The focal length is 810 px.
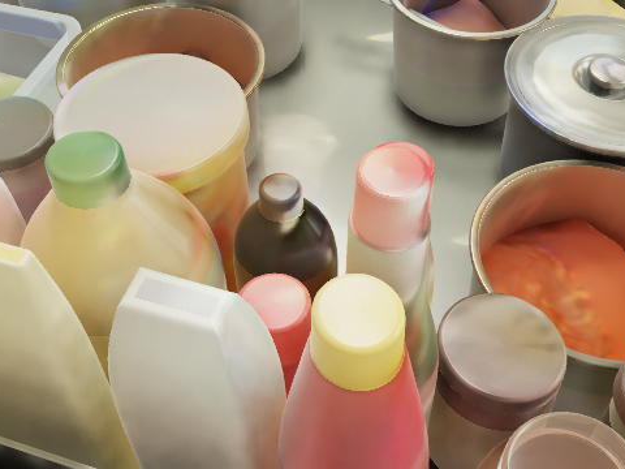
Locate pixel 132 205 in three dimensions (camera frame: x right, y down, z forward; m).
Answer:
(-0.082, -0.013, 0.366)

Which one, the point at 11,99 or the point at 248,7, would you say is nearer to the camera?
the point at 11,99

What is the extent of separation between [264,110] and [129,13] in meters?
0.14

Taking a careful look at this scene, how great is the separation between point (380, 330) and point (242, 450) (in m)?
0.11

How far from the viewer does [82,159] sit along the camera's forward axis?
351 millimetres

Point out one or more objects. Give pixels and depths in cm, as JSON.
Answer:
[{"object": "red sauce bottle", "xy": [360, 386], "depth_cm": 27.7}]

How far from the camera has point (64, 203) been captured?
357 mm

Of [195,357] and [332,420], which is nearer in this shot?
[332,420]

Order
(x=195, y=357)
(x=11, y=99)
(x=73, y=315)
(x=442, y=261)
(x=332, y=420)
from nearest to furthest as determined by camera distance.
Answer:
1. (x=332, y=420)
2. (x=195, y=357)
3. (x=73, y=315)
4. (x=11, y=99)
5. (x=442, y=261)

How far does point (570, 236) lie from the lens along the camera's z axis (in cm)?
56.3

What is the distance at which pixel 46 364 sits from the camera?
13.31 inches

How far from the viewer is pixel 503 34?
23.25 inches

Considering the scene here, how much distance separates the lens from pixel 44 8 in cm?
71.1

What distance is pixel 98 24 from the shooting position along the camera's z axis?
24.98 inches

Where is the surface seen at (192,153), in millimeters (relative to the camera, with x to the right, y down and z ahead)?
(-65, -44, 437)

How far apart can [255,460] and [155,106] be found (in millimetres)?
214

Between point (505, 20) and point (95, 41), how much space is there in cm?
34.8

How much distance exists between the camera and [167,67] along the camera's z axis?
486 mm
